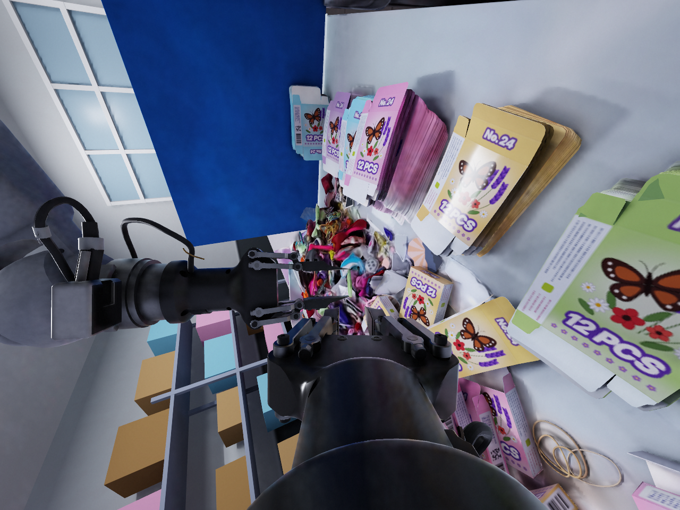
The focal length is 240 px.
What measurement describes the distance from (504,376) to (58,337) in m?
0.404

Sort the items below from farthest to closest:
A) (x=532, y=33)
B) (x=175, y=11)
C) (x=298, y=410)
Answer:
(x=175, y=11) > (x=532, y=33) > (x=298, y=410)

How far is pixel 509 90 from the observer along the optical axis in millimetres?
224

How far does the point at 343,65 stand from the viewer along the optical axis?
0.476m

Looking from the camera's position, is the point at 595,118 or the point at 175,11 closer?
the point at 595,118

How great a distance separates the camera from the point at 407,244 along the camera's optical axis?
1.310 feet

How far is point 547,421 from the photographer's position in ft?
0.810

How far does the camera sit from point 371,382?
0.075m

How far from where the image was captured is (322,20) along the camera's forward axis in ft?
1.650

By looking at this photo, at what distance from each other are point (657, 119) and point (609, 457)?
269mm

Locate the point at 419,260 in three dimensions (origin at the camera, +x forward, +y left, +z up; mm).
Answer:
(378, -125, -9)

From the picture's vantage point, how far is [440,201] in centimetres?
27.8

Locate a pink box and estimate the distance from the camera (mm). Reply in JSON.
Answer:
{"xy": [526, 460], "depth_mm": 257}

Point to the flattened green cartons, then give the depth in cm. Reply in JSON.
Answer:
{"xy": [629, 279], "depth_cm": 14.3}

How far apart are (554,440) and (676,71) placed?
0.314m

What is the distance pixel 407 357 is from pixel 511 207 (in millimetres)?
199

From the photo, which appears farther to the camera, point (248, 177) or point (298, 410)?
point (248, 177)

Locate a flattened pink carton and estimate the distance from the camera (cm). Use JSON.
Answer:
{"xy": [368, 134], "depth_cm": 33.3}

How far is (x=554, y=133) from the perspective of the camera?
19.2 cm

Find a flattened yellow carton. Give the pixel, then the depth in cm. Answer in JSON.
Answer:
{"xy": [490, 165], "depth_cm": 22.0}

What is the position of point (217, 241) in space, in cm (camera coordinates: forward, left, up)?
(69.9, 35.9, 3.9)
